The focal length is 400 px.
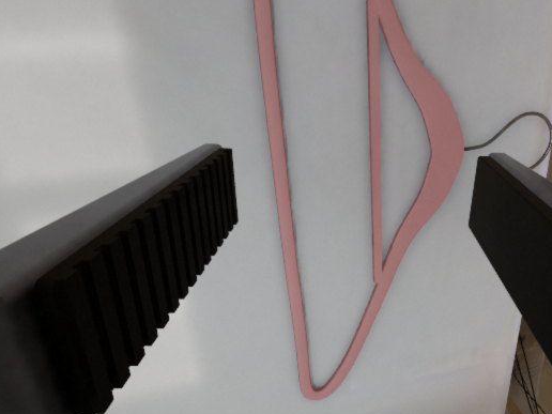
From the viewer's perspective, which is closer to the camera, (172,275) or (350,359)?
(172,275)

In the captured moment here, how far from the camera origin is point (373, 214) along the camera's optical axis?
0.280 m

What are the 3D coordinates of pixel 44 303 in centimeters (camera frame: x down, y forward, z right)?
(1.0, 5.1, -2.4)

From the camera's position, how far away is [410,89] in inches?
9.83

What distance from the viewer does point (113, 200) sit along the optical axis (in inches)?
2.80

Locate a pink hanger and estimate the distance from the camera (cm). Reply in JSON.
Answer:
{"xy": [437, 175], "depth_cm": 27.3}

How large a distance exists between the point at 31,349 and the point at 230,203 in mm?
60

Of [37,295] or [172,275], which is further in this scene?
[172,275]

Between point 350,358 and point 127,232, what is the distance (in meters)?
0.303

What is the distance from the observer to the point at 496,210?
0.079 m

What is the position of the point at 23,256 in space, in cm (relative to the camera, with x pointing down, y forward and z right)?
(0.6, 5.5, -2.8)

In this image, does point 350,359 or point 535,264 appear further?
point 350,359

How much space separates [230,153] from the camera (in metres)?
0.105

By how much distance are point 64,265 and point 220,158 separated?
1.95 inches

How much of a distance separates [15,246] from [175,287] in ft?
0.086

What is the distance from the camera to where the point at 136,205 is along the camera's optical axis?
70 millimetres

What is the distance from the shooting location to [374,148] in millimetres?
262

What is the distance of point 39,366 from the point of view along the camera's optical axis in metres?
0.052
